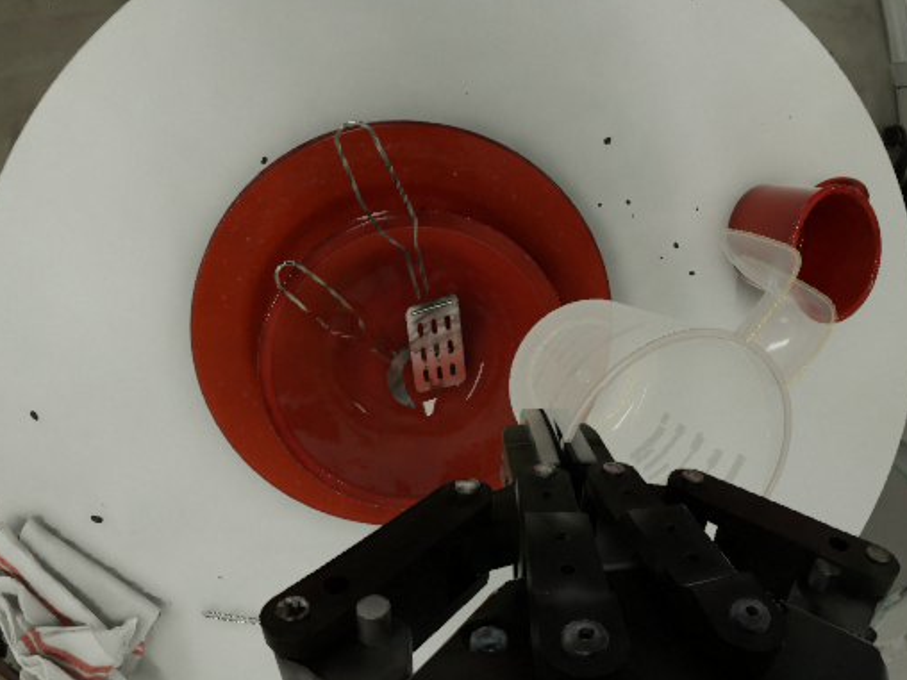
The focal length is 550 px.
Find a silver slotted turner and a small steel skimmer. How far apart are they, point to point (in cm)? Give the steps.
Silver slotted turner: pixel (449, 309), depth ≈ 29.6 cm
Small steel skimmer: pixel (397, 388), depth ≈ 34.1 cm
Offset in the image plane ≈ 5.4 cm
Depth offset = 34.1 − 29.6 = 4.5 cm
Total distance = √(offset in the image plane² + depth offset²) = √(5.4² + 4.5²) = 7.0 cm
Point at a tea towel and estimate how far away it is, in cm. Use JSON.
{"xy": [47, 648], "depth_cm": 31.9}
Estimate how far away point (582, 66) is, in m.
0.30
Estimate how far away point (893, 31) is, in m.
0.91
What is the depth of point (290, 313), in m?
0.27
